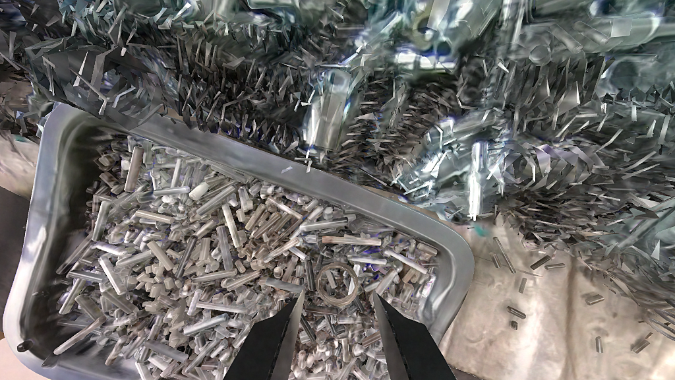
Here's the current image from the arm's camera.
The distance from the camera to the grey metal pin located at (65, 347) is 12.8 cm.
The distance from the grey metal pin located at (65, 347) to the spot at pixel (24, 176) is 12.2 cm.
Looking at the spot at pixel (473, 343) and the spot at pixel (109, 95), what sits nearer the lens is the spot at pixel (109, 95).
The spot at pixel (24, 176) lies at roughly 14.7 cm from the camera.
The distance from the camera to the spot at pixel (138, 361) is 13.3 cm.
